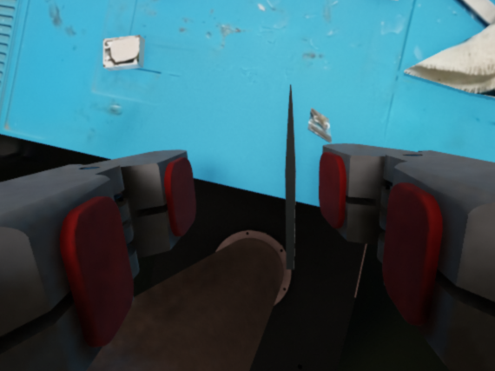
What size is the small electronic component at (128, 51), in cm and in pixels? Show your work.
Physical size ~ 2.9 cm
Endpoints: (103, 55), (144, 50)
Apparent size = sqrt((144 - 103)**2 + (55 - 50)**2) = 41 px
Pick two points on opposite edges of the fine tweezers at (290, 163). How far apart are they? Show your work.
Physical size ~ 11.8 cm
Endpoints: (290, 84), (290, 269)
Apparent size = 269 - 84 = 185 px
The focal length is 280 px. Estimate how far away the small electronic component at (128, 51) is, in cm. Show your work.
Depth = focal length * physical size / apparent size = 280 * 2.9 / 41 = 19.8 cm
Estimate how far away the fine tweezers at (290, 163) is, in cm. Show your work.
Depth = focal length * physical size / apparent size = 280 * 11.8 / 185 = 17.9 cm
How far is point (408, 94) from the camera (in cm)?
17.1
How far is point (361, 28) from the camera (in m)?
0.175
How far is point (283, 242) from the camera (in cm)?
65.8
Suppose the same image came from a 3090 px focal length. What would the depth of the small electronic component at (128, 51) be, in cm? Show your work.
Depth = focal length * physical size / apparent size = 3090 * 2.9 / 41 = 218.6 cm
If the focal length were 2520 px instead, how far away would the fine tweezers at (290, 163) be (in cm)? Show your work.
Depth = focal length * physical size / apparent size = 2520 * 11.8 / 185 = 160.7 cm
